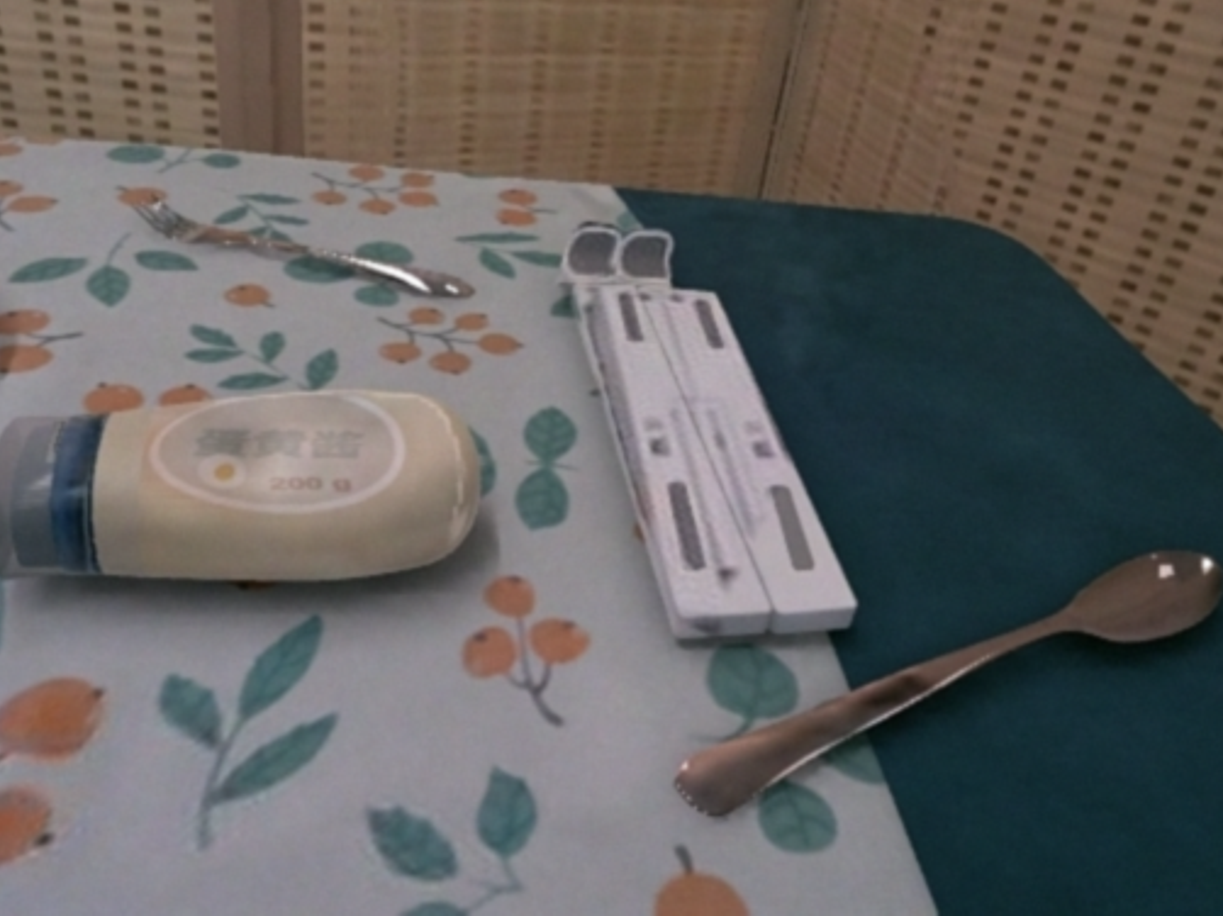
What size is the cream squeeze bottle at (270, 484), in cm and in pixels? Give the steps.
Real span ≈ 11.6 cm
Opposite edges: (93, 484), (479, 484)
Apparent span = 479 − 93 = 386 px
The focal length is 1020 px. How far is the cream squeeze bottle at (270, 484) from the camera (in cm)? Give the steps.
Distance from the camera = focal length × real span / apparent span = 1020 × 11.6 / 386 = 30.7 cm
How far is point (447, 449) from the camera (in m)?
0.334
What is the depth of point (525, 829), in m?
0.271
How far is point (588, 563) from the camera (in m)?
0.361
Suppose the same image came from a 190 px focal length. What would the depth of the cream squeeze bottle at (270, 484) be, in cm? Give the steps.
Distance from the camera = focal length × real span / apparent span = 190 × 11.6 / 386 = 5.7 cm
